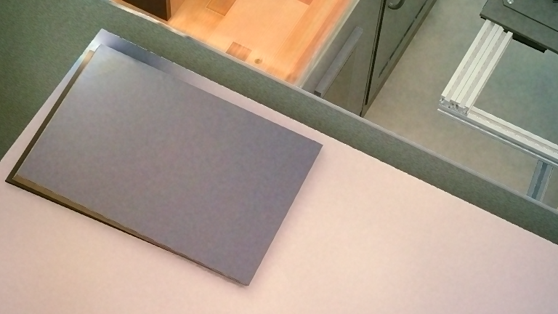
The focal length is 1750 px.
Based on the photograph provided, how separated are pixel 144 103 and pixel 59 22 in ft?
0.807

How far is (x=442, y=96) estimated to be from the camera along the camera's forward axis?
2.251m

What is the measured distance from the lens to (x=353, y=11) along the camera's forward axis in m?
2.518

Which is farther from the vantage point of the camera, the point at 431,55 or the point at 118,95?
the point at 431,55

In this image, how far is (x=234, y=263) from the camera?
195.9cm

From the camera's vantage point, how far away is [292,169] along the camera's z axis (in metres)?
2.033

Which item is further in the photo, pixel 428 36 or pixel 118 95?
pixel 428 36

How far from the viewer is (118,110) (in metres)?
2.063

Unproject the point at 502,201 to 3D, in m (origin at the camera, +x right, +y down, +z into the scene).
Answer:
(0.262, 0.052, 2.053)

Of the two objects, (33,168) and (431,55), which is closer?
(33,168)

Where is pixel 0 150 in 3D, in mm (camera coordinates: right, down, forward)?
(-427, -9, 2687)

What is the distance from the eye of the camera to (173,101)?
6.809 ft

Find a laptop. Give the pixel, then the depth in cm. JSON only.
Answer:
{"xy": [117, 154], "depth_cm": 202.9}

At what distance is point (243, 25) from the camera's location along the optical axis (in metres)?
2.370

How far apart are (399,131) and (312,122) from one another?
32.83 inches

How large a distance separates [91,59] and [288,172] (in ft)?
0.920

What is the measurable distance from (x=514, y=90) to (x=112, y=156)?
115.5 centimetres

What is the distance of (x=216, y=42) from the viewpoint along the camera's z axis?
2.350 meters
